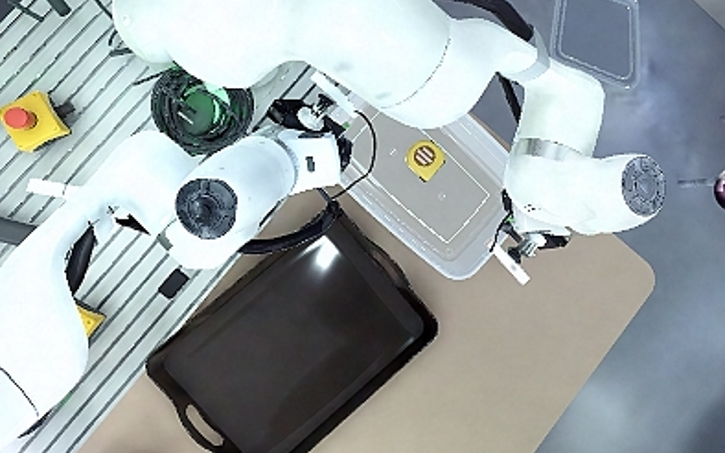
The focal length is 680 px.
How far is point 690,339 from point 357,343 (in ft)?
4.694

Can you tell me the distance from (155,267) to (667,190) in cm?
157.2

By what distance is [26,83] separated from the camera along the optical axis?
1244mm

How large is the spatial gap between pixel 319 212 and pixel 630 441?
151.1 cm

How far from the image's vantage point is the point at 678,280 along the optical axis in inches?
82.15

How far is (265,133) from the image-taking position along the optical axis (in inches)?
33.57

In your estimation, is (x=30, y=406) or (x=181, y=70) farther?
(x=181, y=70)

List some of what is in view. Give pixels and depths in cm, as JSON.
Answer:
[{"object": "dark serving tray", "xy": [313, 310], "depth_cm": 114.5}, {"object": "tape measure", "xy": [420, 155], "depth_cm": 111.1}, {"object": "emergency stop button", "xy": [28, 131], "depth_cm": 119.1}]

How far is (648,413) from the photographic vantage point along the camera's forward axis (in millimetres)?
2095

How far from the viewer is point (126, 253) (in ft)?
4.148

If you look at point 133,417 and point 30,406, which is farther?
point 133,417

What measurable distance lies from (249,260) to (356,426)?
327 millimetres

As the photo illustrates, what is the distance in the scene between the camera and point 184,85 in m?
1.223

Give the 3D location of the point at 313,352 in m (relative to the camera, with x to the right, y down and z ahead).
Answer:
(-0.076, 0.205, 1.147)

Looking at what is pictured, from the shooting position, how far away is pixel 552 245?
35.50 inches

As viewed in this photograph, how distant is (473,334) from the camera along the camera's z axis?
116.4cm

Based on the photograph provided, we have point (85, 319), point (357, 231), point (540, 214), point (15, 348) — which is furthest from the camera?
point (85, 319)

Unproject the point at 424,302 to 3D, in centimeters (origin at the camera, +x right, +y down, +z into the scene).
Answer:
(10.7, 12.9, 115.8)
